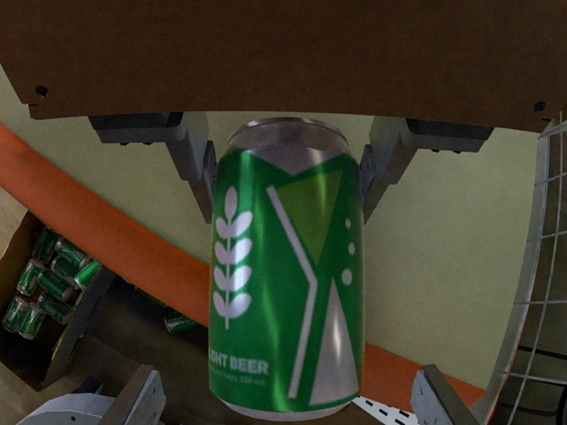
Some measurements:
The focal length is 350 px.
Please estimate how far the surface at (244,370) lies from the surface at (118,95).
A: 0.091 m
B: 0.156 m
A
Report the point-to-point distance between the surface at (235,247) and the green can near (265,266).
0.013 m
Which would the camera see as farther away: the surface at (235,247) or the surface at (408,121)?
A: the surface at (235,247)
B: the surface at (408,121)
A
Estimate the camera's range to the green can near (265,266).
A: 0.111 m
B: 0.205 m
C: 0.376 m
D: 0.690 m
A
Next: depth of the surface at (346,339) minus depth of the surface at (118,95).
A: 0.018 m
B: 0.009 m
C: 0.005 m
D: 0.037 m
D
